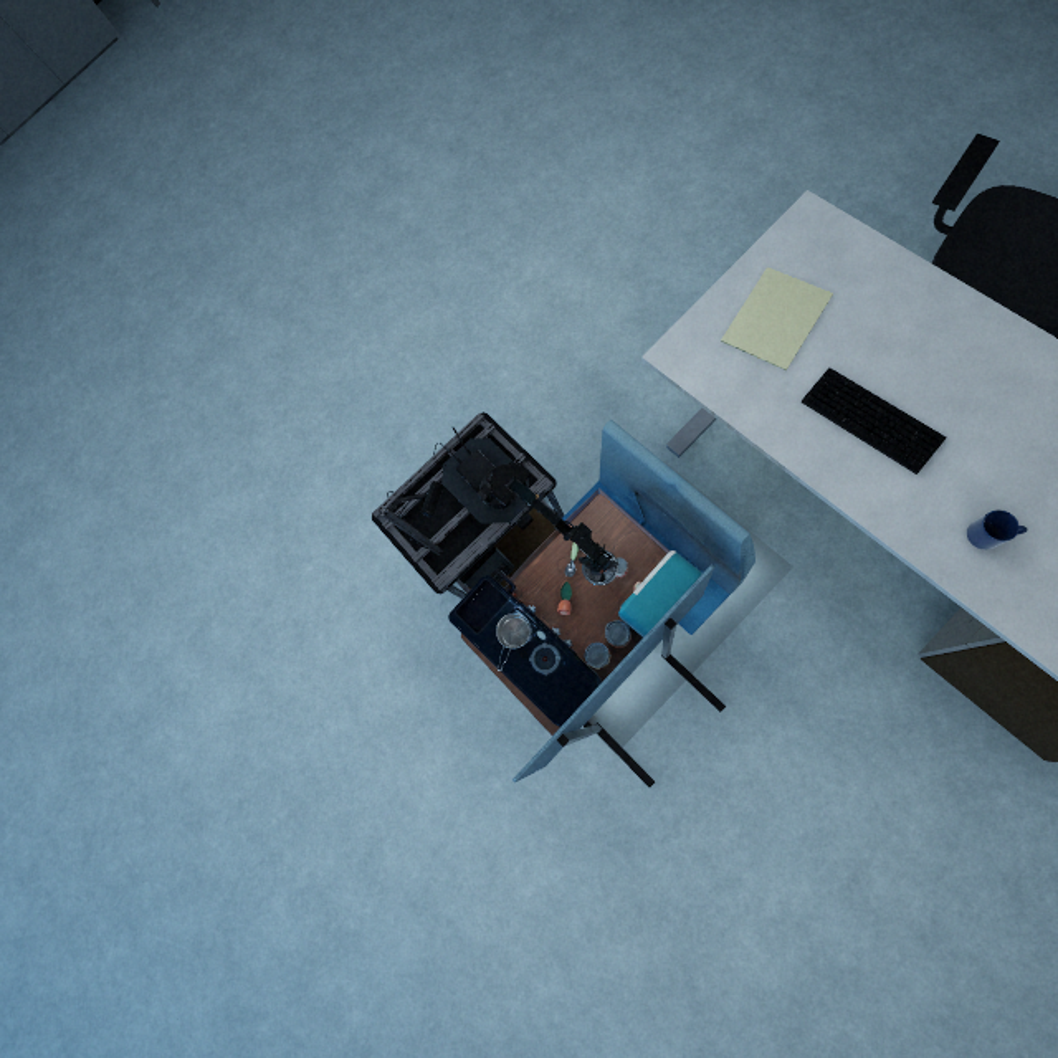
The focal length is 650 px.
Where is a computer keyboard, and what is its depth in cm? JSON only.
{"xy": [903, 432], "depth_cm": 176.9}
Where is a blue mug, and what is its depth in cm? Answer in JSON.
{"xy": [997, 533], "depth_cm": 167.1}
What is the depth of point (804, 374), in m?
1.883
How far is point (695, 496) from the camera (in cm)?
179.2
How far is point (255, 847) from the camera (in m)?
2.544
